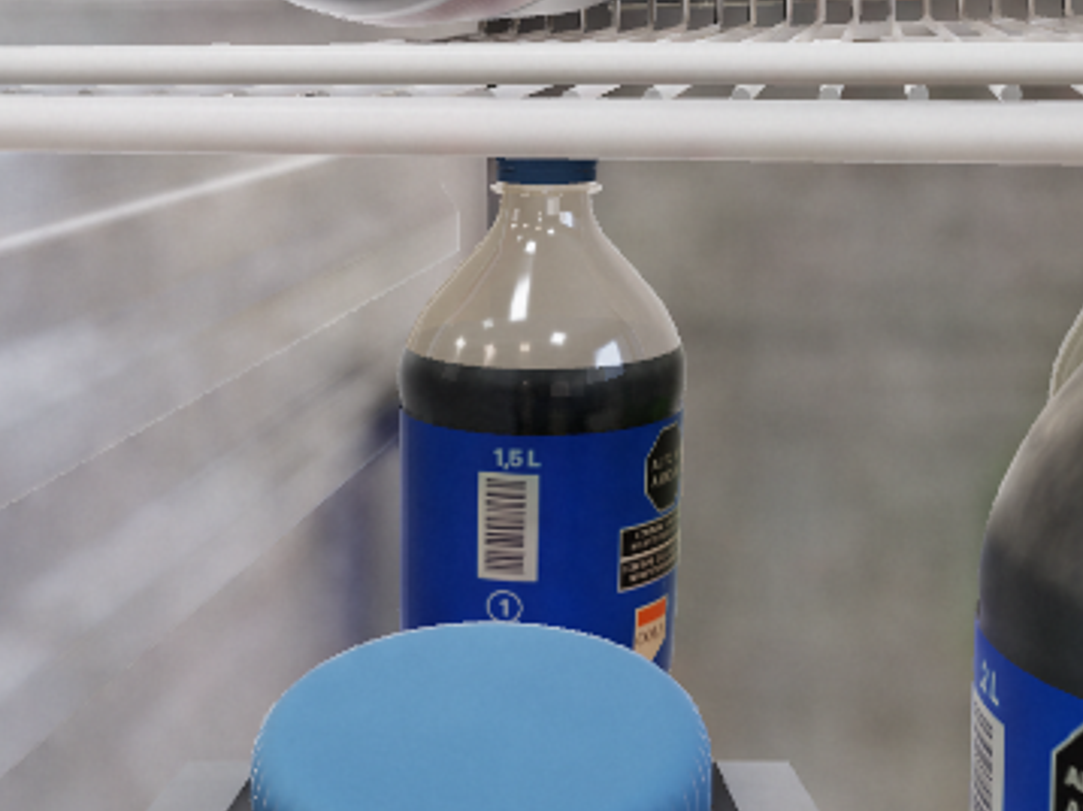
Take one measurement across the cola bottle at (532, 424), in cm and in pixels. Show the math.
Physical span ≈ 8.2 cm
Edges: (399, 419), (683, 430)
Apparent span = √((683 - 399)² + (430 - 419)²) = 284 px
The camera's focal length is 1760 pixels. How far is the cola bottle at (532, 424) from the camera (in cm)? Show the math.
Depth = focal length × physical span / apparent span = 1760 × 8.2 / 284 = 50.8 cm
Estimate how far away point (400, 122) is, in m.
0.21
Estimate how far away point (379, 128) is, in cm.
21.0
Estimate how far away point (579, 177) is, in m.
0.50
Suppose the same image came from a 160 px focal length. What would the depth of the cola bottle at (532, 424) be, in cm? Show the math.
Depth = focal length × physical span / apparent span = 160 × 8.2 / 284 = 4.6 cm
